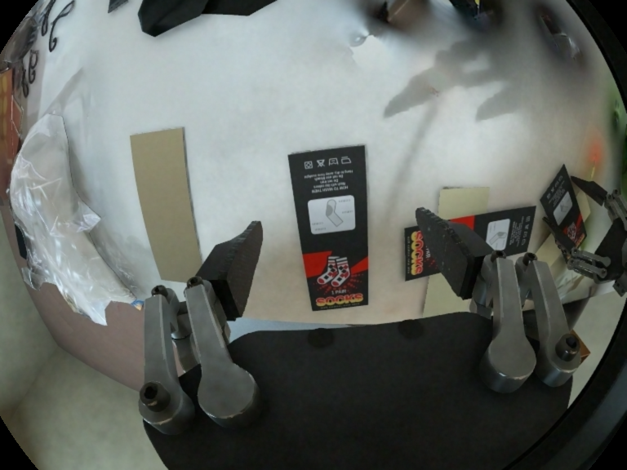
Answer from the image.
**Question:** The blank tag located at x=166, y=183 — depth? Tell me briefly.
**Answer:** 21.3 centimeters, roughly.

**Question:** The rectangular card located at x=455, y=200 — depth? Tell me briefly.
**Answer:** 21.8 centimeters, roughly.

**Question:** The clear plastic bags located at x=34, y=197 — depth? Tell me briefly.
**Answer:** 16.3 centimeters, roughly.

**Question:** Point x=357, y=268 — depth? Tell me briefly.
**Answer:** 25.4 centimeters, roughly.

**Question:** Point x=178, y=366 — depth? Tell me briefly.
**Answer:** 125.1 centimeters, roughly.

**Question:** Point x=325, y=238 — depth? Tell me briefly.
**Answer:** 23.9 centimeters, roughly.

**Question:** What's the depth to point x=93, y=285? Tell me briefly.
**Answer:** Close to 24.0 centimeters.

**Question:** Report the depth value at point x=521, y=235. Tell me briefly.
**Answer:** Roughly 22.9 centimeters.

